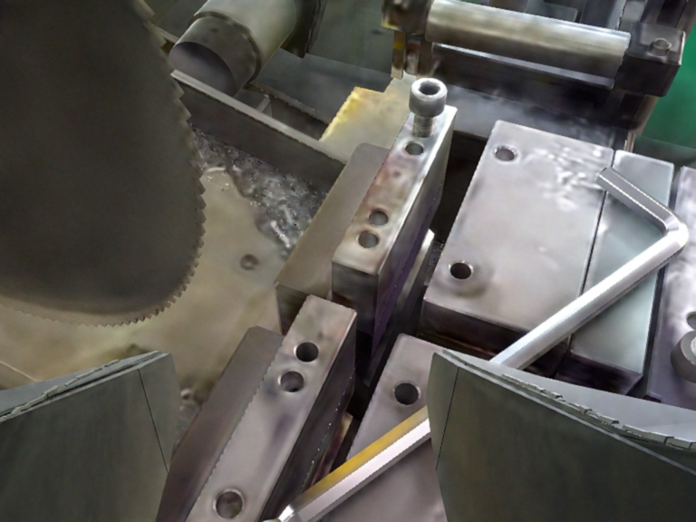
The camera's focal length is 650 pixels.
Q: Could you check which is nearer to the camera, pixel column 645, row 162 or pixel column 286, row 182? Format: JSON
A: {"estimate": "pixel column 645, row 162"}
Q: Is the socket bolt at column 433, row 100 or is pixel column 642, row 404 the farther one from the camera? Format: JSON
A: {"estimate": "socket bolt at column 433, row 100"}
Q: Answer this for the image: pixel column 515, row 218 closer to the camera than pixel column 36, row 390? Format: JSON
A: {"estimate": false}
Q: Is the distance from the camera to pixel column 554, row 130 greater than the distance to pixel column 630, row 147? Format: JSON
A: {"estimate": false}
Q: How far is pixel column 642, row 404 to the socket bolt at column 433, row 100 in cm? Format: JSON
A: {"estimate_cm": 23.4}
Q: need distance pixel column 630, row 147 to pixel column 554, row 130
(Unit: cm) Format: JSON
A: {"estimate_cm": 27.6}
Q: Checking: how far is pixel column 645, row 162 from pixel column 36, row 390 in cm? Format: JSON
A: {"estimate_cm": 28.1}
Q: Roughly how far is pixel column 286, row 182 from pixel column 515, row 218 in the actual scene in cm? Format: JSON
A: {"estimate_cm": 49.4}
